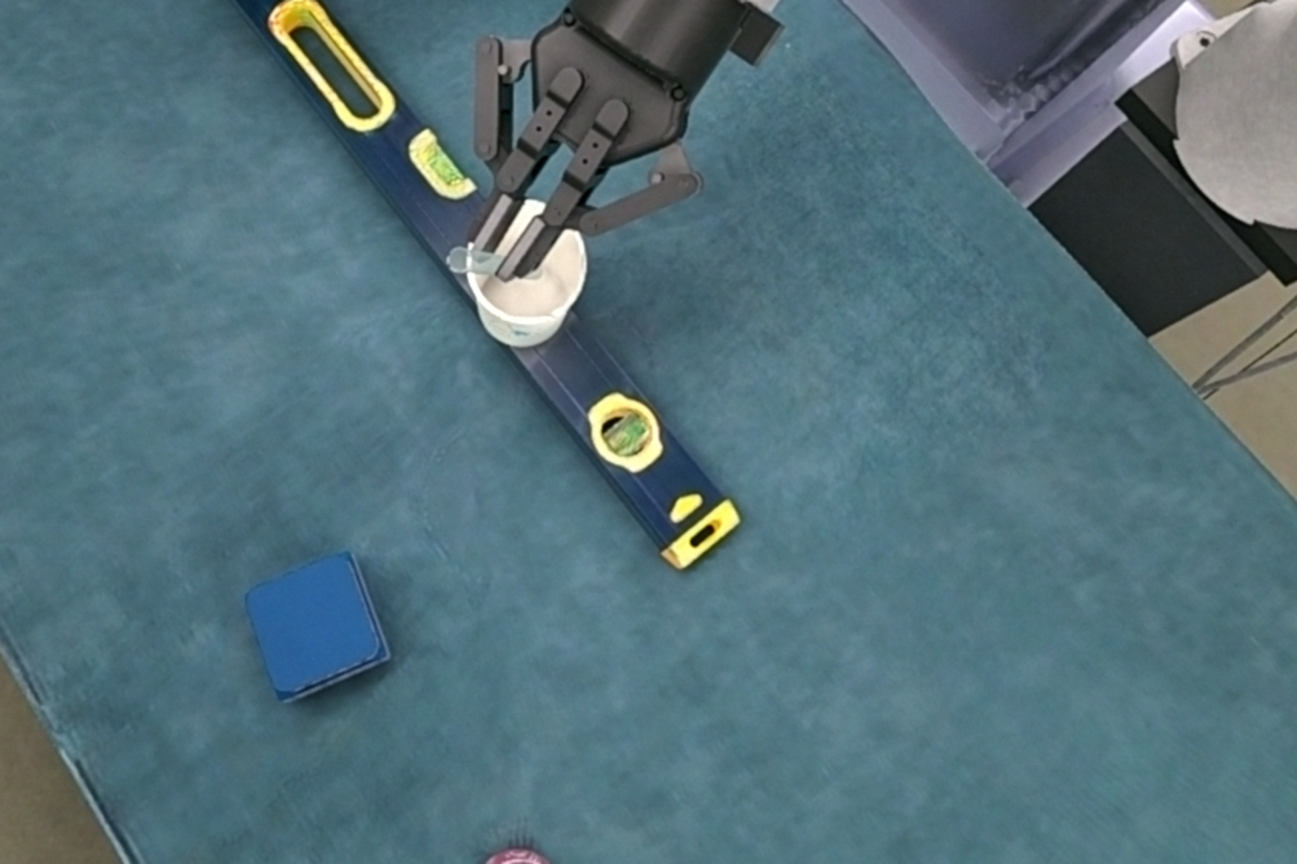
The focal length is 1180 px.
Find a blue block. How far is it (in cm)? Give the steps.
Pixel: (335, 617)
Endpoints: (260, 649), (371, 603)
Apparent size = √((371 - 260)² + (649 - 603)²) = 120 px
True size ≈ 6.4 cm
Depth = focal length × true size / apparent size = 1180 × 6.4 / 120 = 62.9 cm
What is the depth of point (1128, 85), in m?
1.273
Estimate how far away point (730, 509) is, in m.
0.710
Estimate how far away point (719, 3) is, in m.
0.517
